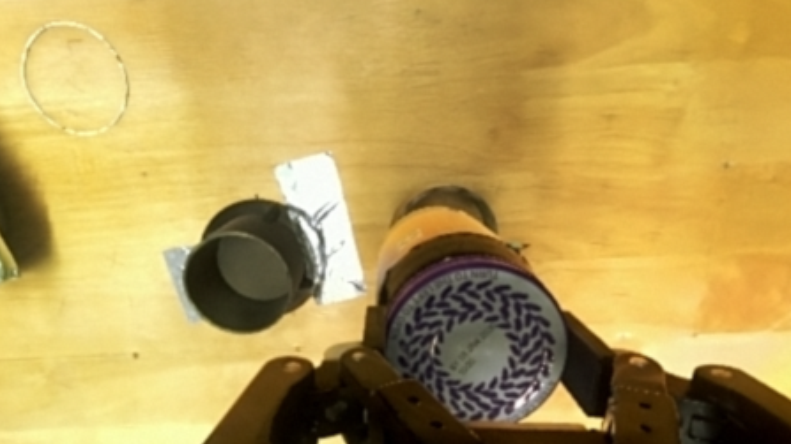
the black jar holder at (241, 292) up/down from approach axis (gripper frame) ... down by 6.2 centimeters
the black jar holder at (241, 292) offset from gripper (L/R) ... left by 16.0 centimeters
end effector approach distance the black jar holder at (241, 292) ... 19.2 centimeters
